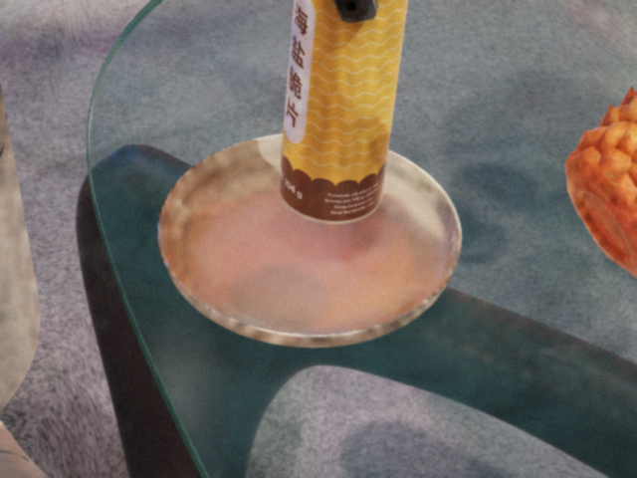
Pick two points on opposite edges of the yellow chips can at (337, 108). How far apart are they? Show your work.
True size ≈ 6.6 cm
Edge pixels: (285, 104), (393, 114)
Size in the image = sqrt((393 - 285)^2 + (114 - 104)^2) = 108 px
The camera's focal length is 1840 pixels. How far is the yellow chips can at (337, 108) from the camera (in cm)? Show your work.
Distance = focal length * true size / size in the image = 1840 * 6.6 / 108 = 112.4 cm
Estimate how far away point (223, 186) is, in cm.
124.2
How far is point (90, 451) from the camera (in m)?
1.582
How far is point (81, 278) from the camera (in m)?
1.742
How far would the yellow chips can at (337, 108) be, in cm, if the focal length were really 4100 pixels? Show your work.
Distance = focal length * true size / size in the image = 4100 * 6.6 / 108 = 250.6 cm
